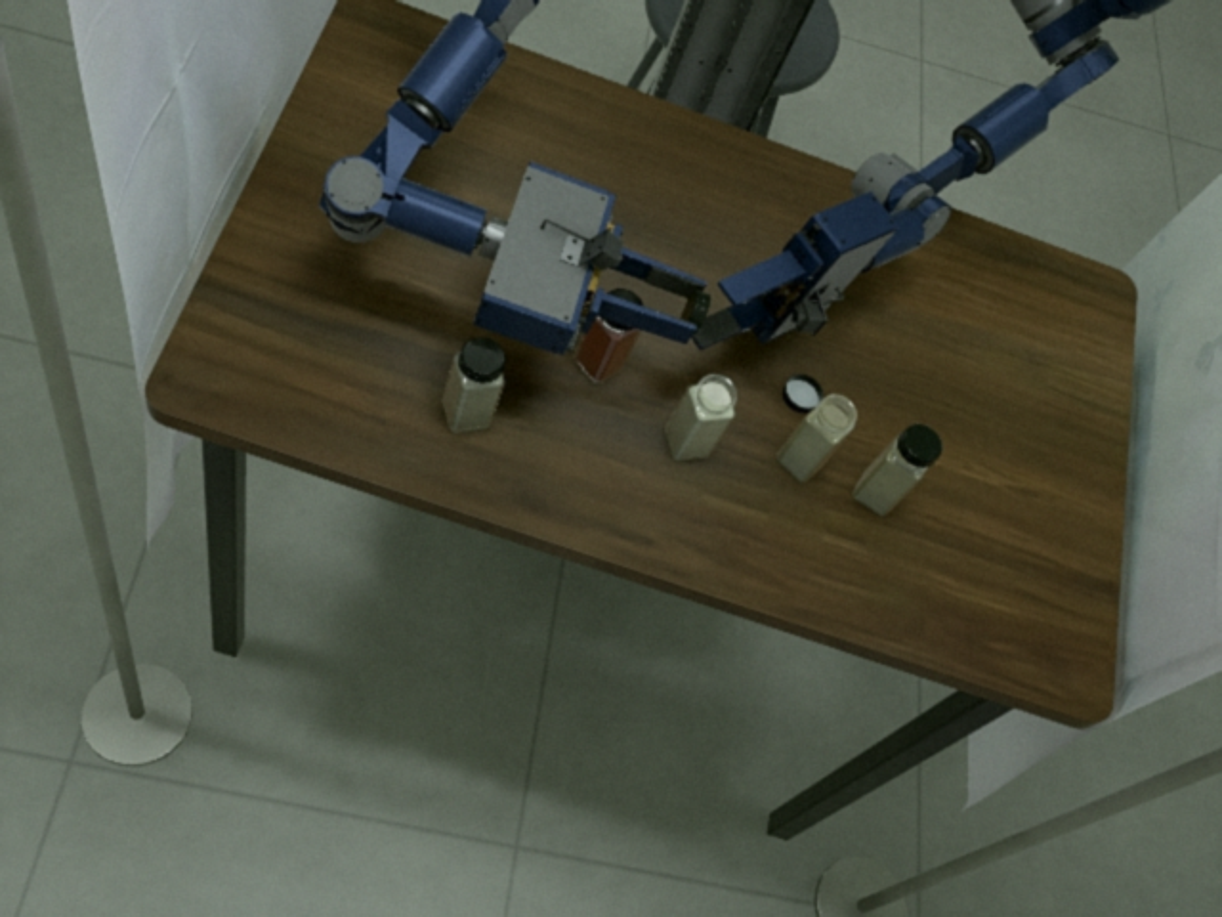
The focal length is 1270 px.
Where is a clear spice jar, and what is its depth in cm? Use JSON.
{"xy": [699, 438], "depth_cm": 119.7}
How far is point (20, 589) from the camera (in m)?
1.753
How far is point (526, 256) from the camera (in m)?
1.087
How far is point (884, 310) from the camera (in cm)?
139.3
